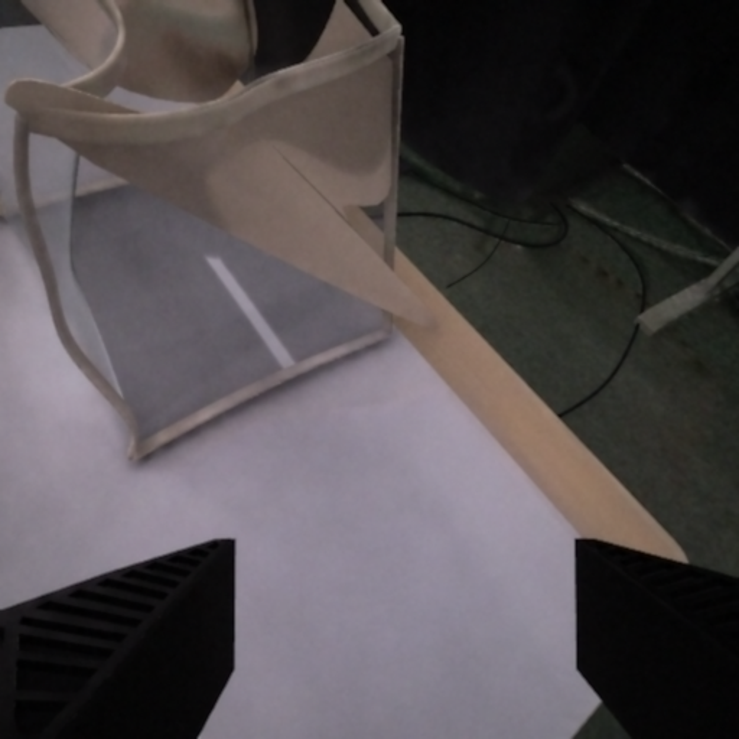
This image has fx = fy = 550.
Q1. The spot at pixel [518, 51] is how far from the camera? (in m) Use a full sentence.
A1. From where the picture was taken, the spot at pixel [518, 51] is about 1.326m away.

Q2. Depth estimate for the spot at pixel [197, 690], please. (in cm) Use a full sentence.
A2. In camera coordinates, the spot at pixel [197, 690] has a depth of 9.0cm.

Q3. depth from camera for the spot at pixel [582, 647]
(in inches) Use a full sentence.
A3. In camera coordinates, the spot at pixel [582, 647] has a depth of 4.3in.

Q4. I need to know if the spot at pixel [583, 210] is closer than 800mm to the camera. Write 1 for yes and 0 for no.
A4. 0

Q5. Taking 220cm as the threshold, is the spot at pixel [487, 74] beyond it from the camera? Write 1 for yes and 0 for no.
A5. 0

